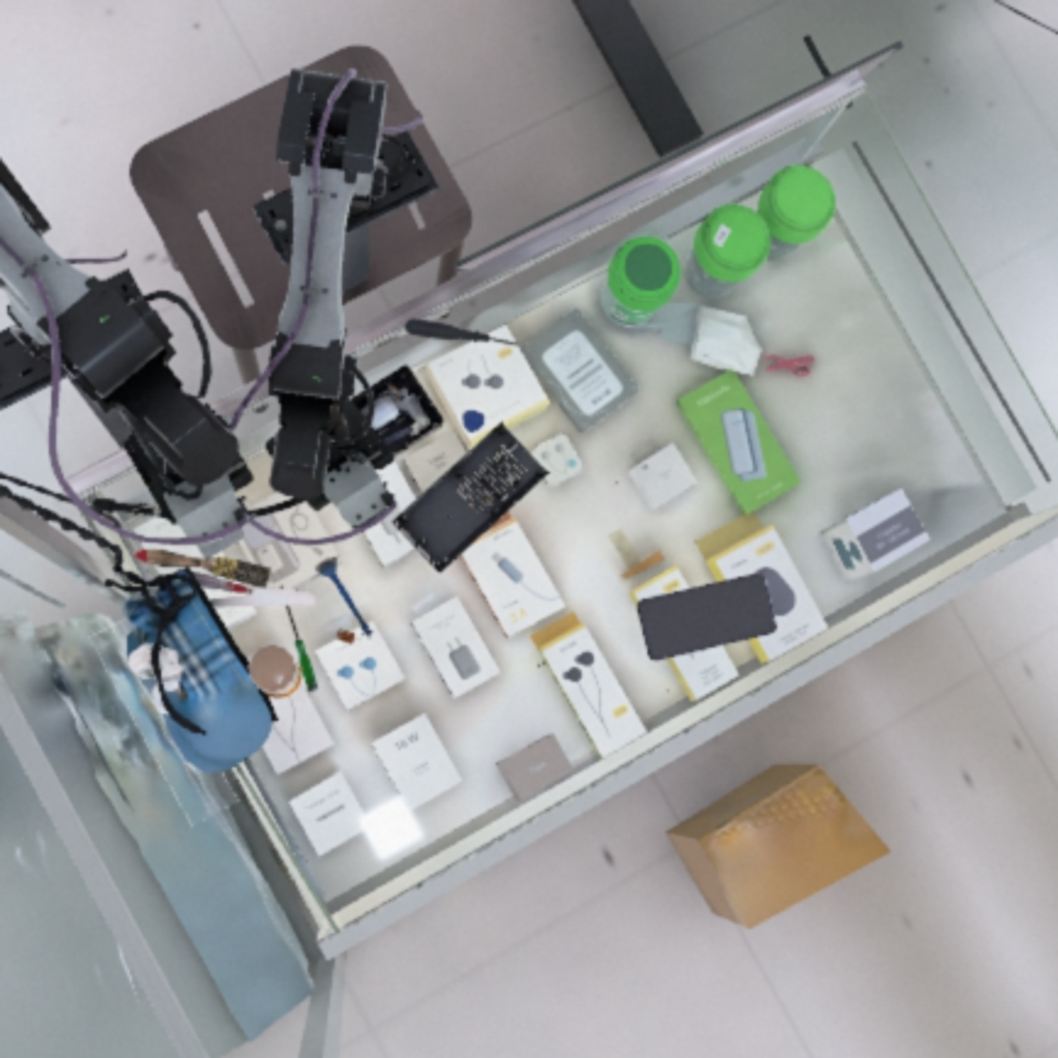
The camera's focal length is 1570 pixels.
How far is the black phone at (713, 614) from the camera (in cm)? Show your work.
Physical span ≈ 16.3 cm
Edge pixels: (643, 631), (772, 601)
Span in the image = √((772 - 643)² + (631 - 601)²) = 132 px
Distance = focal length · physical span / span in the image = 1570 · 16.3 / 132 = 193.9 cm
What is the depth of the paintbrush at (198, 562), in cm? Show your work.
Physical span ≈ 15.1 cm
Edge pixels: (139, 550), (268, 578)
Span in the image = √((268 - 139)² + (578 - 550)²) = 132 px
Distance = focal length · physical span / span in the image = 1570 · 15.1 / 132 = 179.6 cm
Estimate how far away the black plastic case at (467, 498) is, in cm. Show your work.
Physical span ≈ 18.0 cm
Edge pixels: (415, 547), (525, 447)
Span in the image = √((525 - 415)² + (547 - 447)²) = 149 px
Distance = focal length · physical span / span in the image = 1570 · 18.0 / 149 = 189.7 cm
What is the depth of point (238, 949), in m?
1.880
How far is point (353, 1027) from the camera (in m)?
2.515
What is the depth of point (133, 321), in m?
1.288
